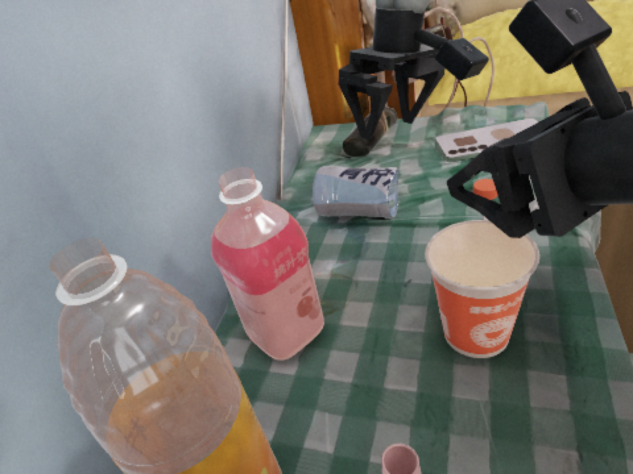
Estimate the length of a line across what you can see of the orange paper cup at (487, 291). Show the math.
Physical span: about 8.4 cm
Endpoints: (429, 269), (520, 304)
Span in the image = sqrt((520 - 429)^2 + (304 - 269)^2) = 97 px
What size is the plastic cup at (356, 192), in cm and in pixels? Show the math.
Physical span: about 12.7 cm
Endpoints: (312, 191), (398, 193)
Span in the image = sqrt((398 - 312)^2 + (193 - 191)^2) = 86 px
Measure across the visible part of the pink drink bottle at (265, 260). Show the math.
Physical span: about 9.1 cm
Endpoints: (224, 279), (307, 242)
Span in the image = sqrt((307 - 224)^2 + (279 - 242)^2) = 91 px
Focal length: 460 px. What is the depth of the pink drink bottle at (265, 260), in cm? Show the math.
Distance = focal length * physical span / span in the image = 460 * 9.1 / 91 = 46.0 cm
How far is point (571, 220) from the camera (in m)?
0.30
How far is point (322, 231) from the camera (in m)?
0.65
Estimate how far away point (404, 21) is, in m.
0.52
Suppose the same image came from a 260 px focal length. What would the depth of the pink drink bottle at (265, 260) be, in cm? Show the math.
Distance = focal length * physical span / span in the image = 260 * 9.1 / 91 = 26.0 cm
